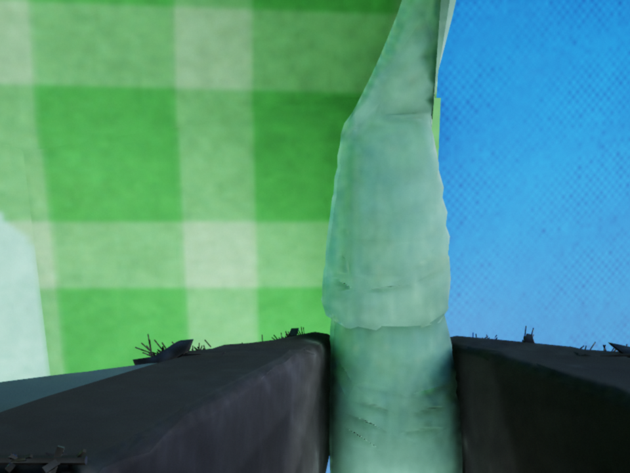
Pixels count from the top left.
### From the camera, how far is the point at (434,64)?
10.0 centimeters

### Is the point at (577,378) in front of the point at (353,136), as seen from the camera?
Yep

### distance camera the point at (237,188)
16.6 centimeters

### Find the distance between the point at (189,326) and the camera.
17.5 centimeters

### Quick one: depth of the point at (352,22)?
15.9 centimeters

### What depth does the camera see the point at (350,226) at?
8.9 centimeters

